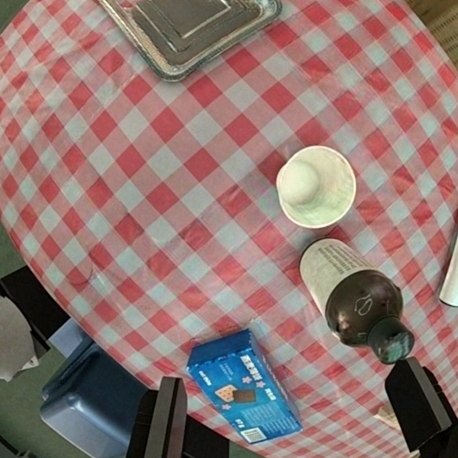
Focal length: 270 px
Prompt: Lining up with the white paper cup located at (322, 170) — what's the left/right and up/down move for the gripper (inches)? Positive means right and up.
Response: (2.9, 1.1)

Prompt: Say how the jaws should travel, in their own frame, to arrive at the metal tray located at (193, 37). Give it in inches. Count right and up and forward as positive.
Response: (-3.0, 7.4, 11.2)

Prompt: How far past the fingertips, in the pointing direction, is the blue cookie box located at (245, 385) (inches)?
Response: 5.4

